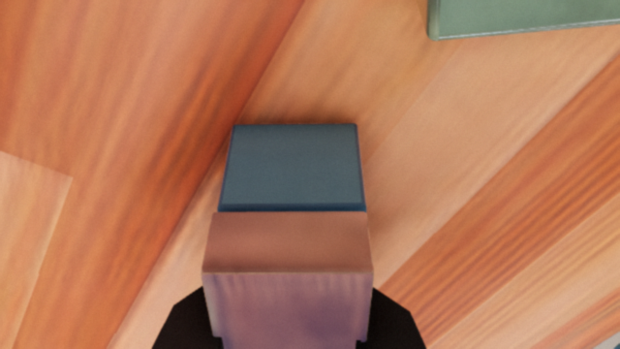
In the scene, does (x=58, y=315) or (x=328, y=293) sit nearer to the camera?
(x=328, y=293)

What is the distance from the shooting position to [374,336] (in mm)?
107

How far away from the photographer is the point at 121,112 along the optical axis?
0.13 metres

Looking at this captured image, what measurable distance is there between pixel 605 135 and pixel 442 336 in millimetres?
85

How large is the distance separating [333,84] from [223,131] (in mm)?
28

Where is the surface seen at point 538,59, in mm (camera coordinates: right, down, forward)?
(47, -24, 116)

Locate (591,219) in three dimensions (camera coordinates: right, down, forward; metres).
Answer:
(0.074, 0.012, 0.147)

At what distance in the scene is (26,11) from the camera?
11.0cm

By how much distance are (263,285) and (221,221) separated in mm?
15

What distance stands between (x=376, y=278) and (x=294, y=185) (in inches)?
2.51

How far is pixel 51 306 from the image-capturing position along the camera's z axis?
6.81 inches

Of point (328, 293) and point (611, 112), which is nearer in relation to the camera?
point (328, 293)

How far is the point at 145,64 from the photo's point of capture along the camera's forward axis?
11.8 cm

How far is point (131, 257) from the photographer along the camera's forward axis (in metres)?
0.16

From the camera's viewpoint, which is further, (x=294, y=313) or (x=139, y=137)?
(x=139, y=137)

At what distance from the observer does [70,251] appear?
15.6cm

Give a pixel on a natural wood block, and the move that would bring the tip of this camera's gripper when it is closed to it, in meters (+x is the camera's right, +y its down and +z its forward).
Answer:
(246,271), offset (-0.007, -0.015, -0.029)

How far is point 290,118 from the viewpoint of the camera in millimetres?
126
